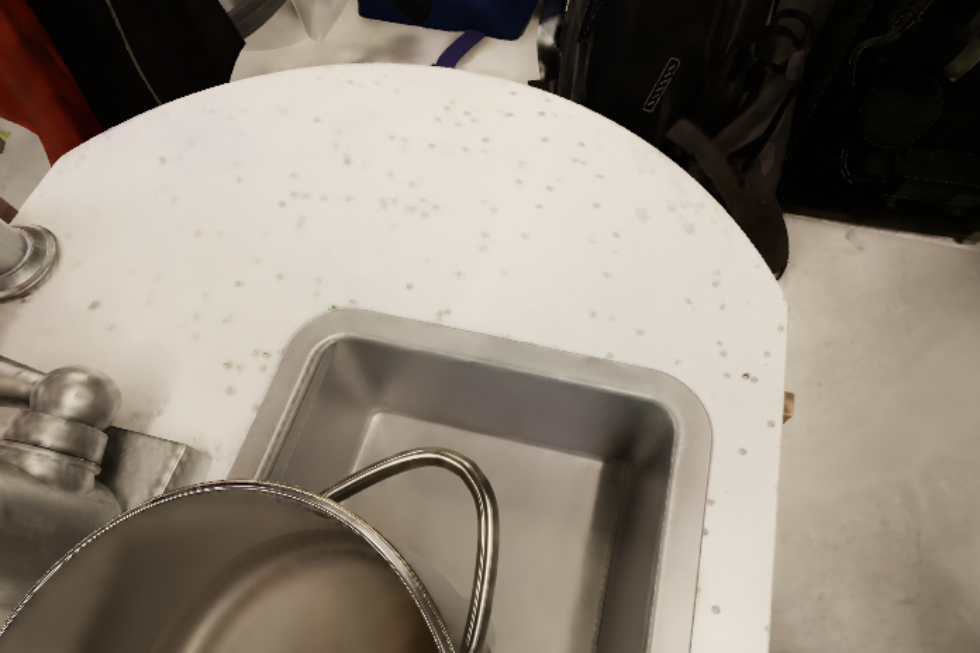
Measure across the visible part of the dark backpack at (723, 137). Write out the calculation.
Physical span ≈ 17.3 cm
Endpoints: (669, 131), (786, 144)
Span in the image = √((786 - 669)² + (144 - 131)²) = 118 px
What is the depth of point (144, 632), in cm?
16.5
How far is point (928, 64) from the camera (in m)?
0.755
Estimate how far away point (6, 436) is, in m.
0.169
